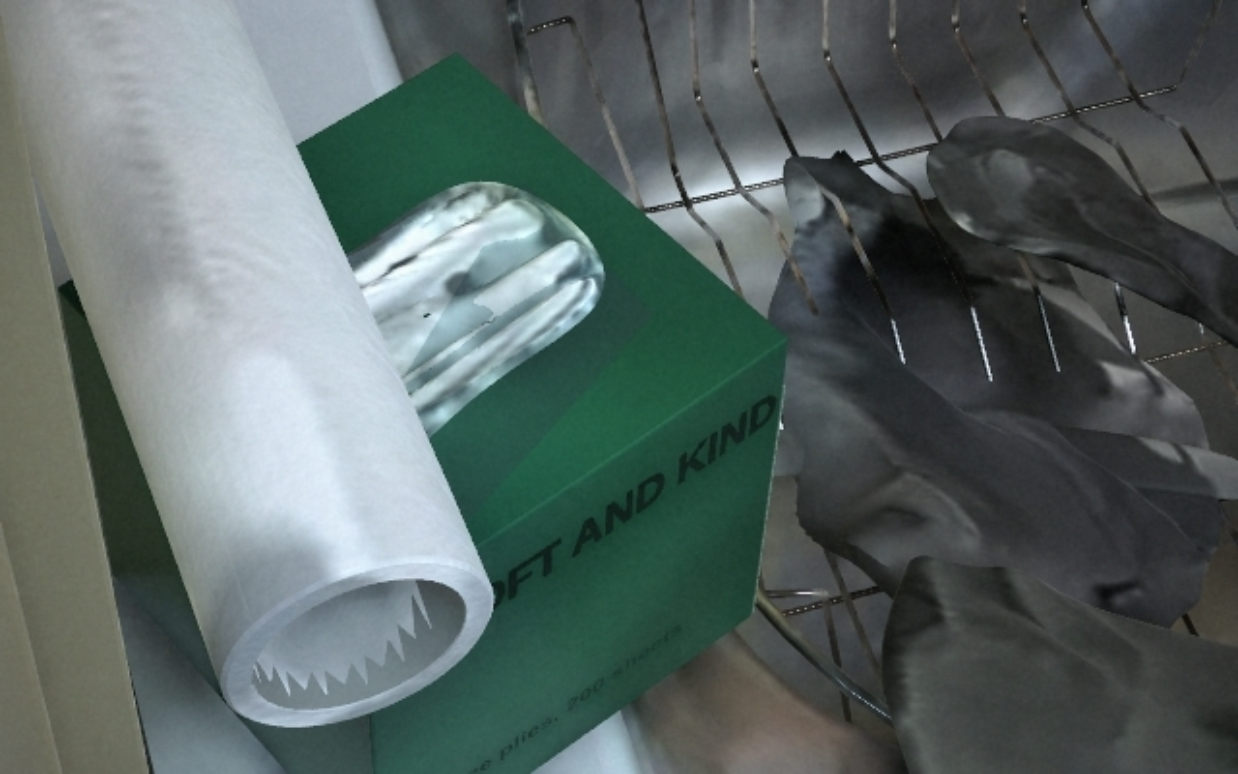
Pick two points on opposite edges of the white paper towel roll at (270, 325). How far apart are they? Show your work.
Real span ~ 5.6 cm
Edges: (112, 383), (361, 293)
Span in the image = sqrt((361 - 112)**2 + (383 - 293)**2) = 265 px
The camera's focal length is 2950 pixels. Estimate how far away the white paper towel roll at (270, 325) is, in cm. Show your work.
Distance = focal length * real span / span in the image = 2950 * 5.6 / 265 = 62.3 cm
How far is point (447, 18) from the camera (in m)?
0.920
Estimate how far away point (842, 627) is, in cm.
100.3
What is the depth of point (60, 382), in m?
0.400
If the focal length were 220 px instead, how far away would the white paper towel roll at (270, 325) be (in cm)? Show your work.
Distance = focal length * real span / span in the image = 220 * 5.6 / 265 = 4.6 cm
